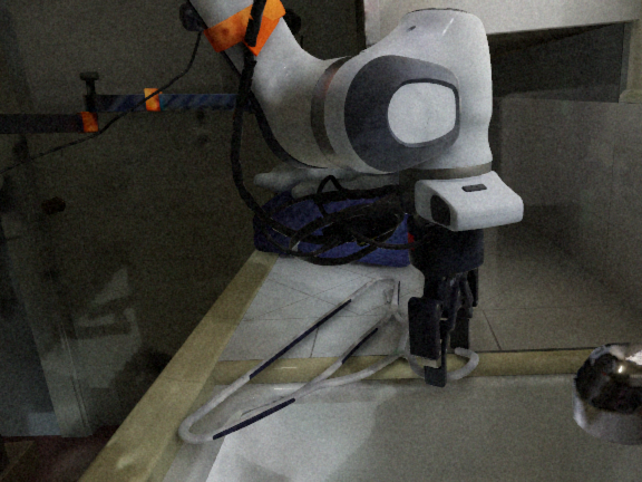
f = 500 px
| the tap spout at (615, 378) camera range (meters) | 0.152 |
| farther one between the white hanger at (229, 427) and pixel (545, 285) | pixel (545, 285) |
| closer one (pixel (535, 186), pixel (573, 443)) | pixel (573, 443) |
| farther target (pixel (545, 65), pixel (99, 97)) | pixel (545, 65) |
| distance between the white hanger at (229, 427) and the tap spout at (615, 378) (meters) | 0.376 |
| pixel (507, 261) or pixel (76, 375) farther away | pixel (76, 375) |
| pixel (535, 186) / pixel (507, 261) distance (meters) | 0.241 |
